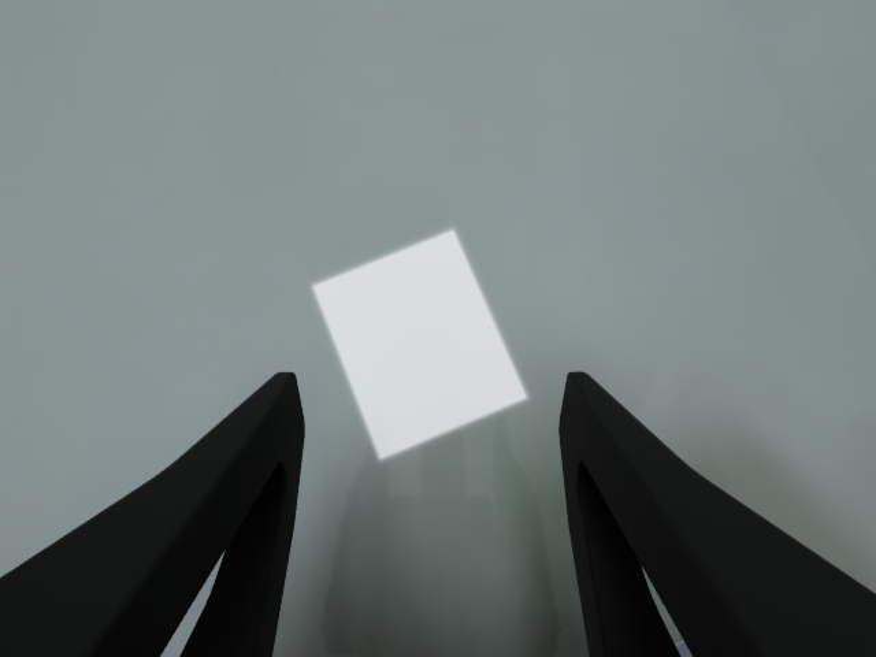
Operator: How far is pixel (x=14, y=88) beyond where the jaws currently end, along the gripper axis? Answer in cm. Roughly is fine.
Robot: Approx. 12 cm.
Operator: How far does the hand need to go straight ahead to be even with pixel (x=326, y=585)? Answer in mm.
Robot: 12 mm ahead.
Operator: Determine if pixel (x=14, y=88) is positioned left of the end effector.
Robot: Yes
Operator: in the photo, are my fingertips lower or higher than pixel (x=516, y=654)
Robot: The fingertips are higher in the photo.
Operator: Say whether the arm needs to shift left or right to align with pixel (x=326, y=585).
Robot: Going by the photo, left.
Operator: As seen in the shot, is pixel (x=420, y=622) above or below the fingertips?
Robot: Pixel (x=420, y=622) appears below the fingertips in the shot.
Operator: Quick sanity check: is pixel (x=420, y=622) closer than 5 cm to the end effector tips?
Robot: No
